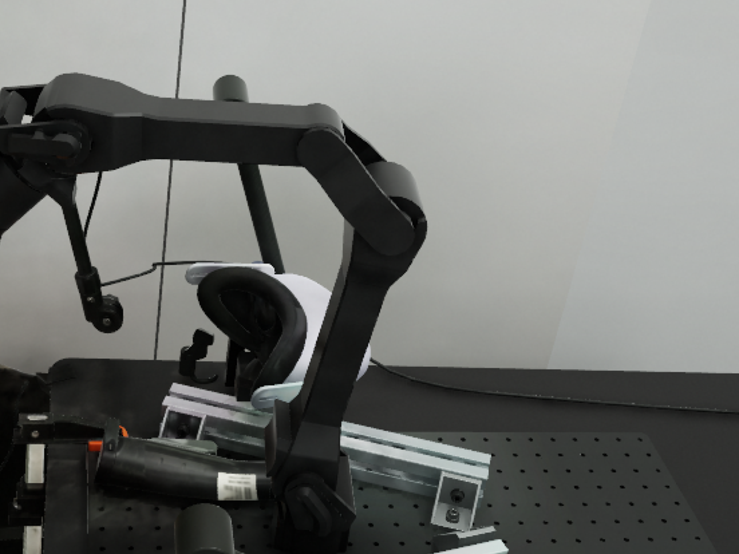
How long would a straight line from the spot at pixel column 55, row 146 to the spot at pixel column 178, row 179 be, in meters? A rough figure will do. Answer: 1.1
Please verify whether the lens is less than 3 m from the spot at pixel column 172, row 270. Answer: Yes
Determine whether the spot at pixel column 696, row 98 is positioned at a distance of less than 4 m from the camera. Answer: Yes
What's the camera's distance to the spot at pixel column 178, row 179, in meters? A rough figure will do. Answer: 1.9
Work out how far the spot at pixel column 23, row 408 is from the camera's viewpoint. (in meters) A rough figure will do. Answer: 1.9
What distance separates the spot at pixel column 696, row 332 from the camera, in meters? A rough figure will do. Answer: 2.4
